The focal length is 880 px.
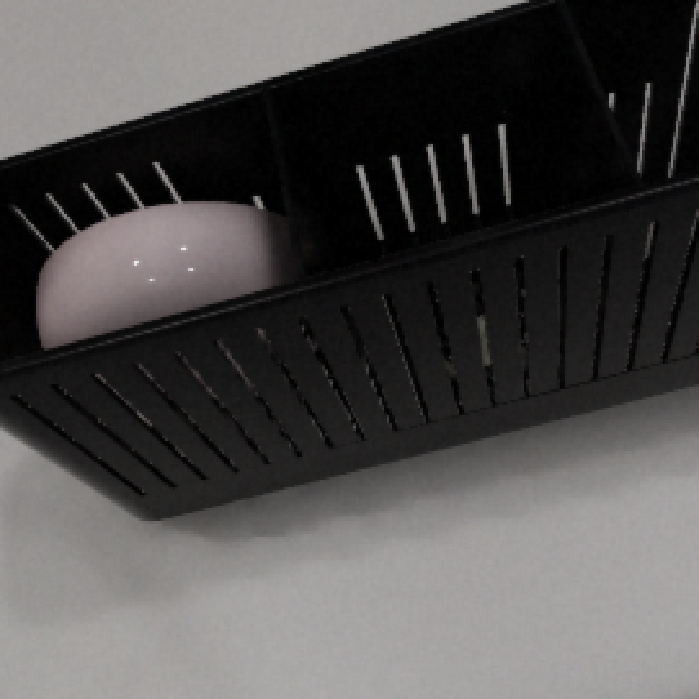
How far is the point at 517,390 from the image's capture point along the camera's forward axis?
25.1 cm

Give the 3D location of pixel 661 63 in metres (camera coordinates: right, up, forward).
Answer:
(0.080, 0.073, 0.230)

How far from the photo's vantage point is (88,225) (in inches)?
9.61

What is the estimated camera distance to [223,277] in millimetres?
227

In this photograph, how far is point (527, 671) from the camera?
0.242 metres

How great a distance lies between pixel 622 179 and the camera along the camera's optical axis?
18.8cm

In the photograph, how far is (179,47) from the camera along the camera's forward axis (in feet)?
1.337

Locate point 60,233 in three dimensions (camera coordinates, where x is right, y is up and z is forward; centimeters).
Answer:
(-7.9, 3.1, 24.5)

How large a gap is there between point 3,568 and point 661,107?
25.0 centimetres

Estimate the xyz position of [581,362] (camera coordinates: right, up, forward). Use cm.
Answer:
(6.4, -0.4, 24.3)

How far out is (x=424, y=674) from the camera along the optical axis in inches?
9.73

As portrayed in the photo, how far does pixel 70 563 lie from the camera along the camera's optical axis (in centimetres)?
28.9

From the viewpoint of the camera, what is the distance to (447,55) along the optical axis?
0.709ft
